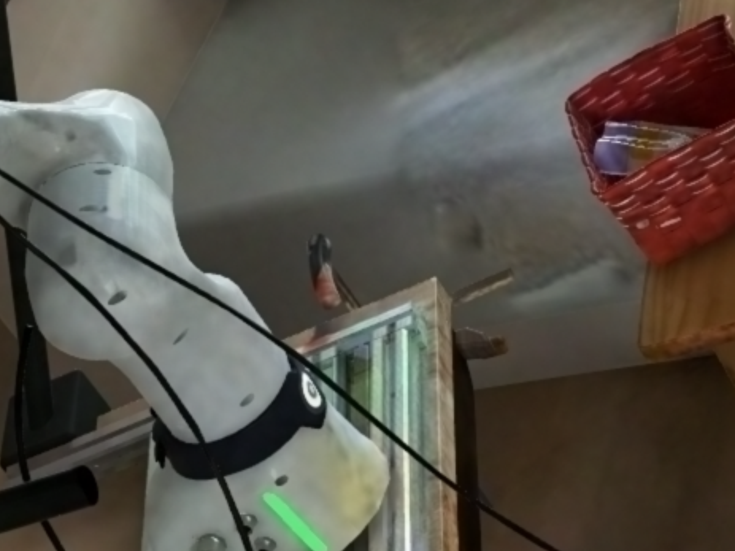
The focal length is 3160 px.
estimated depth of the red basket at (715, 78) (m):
2.28
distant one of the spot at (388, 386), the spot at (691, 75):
spot at (388, 386)
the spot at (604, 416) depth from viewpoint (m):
3.64
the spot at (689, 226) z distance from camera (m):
2.21
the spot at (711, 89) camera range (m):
2.29
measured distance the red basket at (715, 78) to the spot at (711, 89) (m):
0.01
